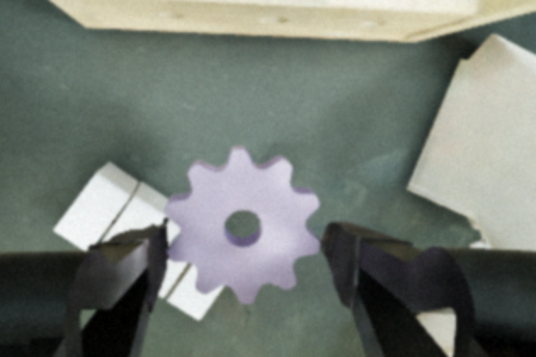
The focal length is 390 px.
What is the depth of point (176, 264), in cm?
20.6
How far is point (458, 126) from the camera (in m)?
0.23
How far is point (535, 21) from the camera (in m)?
0.27
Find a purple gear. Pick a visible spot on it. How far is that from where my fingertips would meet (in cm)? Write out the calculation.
Where the fingertips would meet: at (242, 240), depth ≈ 14.2 cm
Purple gear: at (256, 184), depth ≈ 13.1 cm
Forward = object depth - fingertip depth = 13.1 - 14.2 = -1.1 cm
Right of the fingertips ≈ 0.4 cm
Down from the fingertips ≈ -2.1 cm
Total distance = √(forward² + right² + down²) = √((-1.1)² + 0.4² + (-2.1)²) = 2.4 cm
